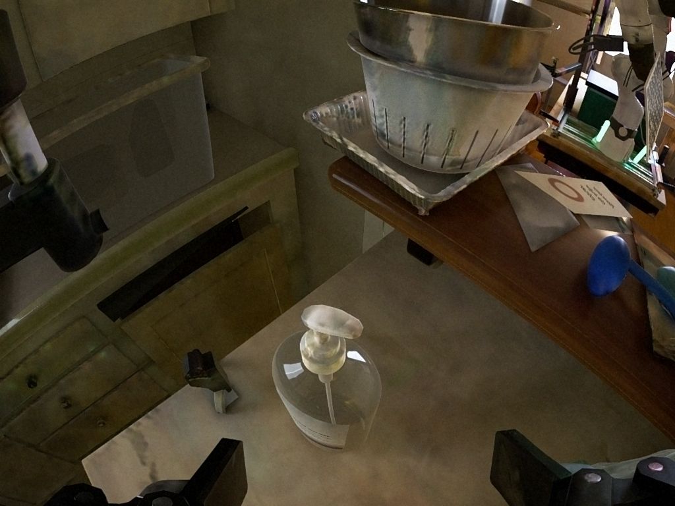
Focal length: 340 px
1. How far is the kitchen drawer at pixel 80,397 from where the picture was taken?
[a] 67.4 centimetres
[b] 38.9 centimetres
a
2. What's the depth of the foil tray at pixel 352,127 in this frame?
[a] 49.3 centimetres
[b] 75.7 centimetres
a
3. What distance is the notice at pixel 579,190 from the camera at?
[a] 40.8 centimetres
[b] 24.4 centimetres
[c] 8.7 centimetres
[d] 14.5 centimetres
a
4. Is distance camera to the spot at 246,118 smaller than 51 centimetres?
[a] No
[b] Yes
a
